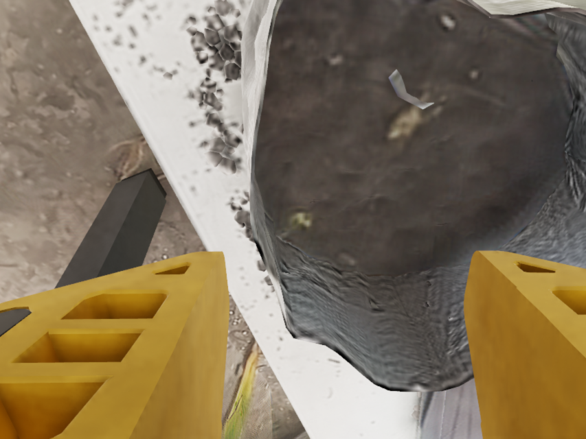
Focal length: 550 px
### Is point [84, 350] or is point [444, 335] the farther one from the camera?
point [444, 335]

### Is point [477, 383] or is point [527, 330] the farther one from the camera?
point [477, 383]

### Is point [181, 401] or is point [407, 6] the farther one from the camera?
point [407, 6]

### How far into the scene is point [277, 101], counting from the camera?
around 16.9 centimeters

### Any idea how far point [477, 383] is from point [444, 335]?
around 8.2 centimeters

